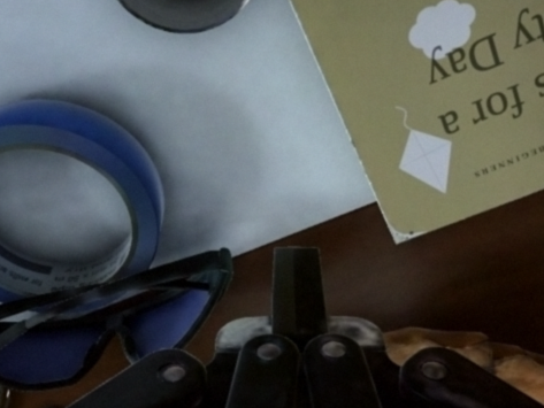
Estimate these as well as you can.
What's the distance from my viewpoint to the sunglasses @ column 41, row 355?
32.6 cm
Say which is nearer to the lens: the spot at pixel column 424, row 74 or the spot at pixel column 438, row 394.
the spot at pixel column 438, row 394
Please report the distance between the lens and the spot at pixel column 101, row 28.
26.5 cm
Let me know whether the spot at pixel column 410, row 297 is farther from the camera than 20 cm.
yes
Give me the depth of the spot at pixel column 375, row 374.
13.4 cm
